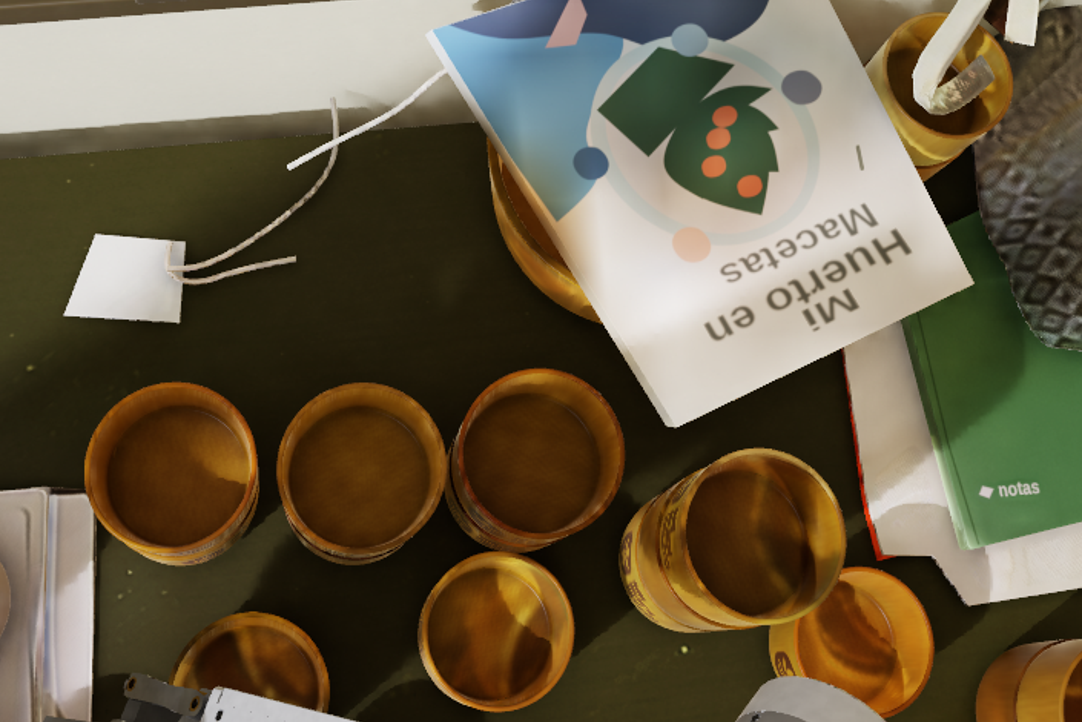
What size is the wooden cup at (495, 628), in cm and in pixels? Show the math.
True span ≈ 8.3 cm
Edge pixels: (495, 551), (495, 710)
Apparent span = 710 - 551 = 159 px
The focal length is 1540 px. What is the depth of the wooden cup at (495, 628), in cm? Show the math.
Depth = focal length × true span / apparent span = 1540 × 8.3 / 159 = 80.4 cm
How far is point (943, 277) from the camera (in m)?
0.932
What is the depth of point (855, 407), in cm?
97.1
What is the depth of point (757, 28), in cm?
91.3
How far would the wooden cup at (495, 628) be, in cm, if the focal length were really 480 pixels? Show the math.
Depth = focal length × true span / apparent span = 480 × 8.3 / 159 = 25.1 cm
